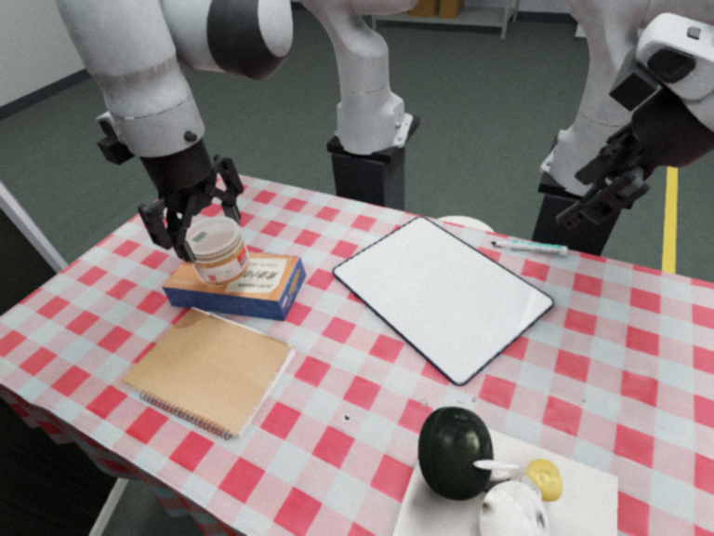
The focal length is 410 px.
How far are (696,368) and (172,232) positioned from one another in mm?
726

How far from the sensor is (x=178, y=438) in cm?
54.8

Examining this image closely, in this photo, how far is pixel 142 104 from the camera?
0.418 m

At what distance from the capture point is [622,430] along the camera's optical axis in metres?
0.513

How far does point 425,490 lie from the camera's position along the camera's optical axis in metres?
0.447

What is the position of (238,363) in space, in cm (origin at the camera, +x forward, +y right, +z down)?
(60.9, -17.4, 14.0)

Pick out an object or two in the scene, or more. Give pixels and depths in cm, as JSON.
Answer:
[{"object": "green marker", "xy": [528, 247], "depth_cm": 72.9}, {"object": "brown spiral notebook", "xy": [221, 355], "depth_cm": 62.1}, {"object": "whiteboard", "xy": [482, 321], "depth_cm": 63.5}, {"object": "clear plastic jar", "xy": [222, 269], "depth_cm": 59.2}]

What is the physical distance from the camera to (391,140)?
98.1cm

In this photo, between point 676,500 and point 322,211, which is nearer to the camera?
point 676,500

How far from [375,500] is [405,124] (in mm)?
865

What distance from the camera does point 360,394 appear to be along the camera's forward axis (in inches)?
22.57

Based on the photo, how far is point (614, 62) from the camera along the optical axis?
2.170ft

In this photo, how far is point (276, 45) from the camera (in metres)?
0.425

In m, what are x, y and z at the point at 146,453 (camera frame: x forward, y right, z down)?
(0.538, -0.273, 0.241)

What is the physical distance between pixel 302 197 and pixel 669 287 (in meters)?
0.689

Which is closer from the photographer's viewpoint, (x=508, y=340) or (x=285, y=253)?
(x=508, y=340)

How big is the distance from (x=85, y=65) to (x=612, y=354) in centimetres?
72.0
